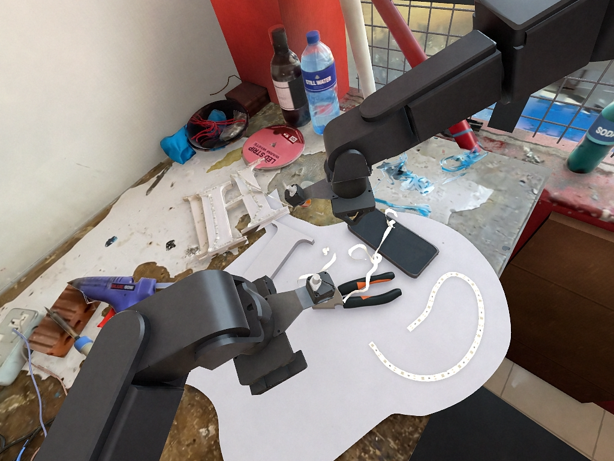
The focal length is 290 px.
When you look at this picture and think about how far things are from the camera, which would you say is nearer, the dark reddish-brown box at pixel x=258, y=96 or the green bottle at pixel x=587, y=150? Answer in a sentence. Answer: The green bottle is in front.
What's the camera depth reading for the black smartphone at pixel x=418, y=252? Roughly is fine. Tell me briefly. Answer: About 53 centimetres.
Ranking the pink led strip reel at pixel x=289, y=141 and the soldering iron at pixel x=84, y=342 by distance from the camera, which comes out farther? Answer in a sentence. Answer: The pink led strip reel is further away.
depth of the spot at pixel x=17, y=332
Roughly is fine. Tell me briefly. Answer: Roughly 58 centimetres from the viewpoint.
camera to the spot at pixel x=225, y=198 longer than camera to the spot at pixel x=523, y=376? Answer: no
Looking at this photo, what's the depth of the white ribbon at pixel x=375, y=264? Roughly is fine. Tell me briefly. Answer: Estimated at 53 centimetres.
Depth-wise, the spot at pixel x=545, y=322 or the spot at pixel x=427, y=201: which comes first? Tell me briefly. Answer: the spot at pixel x=427, y=201
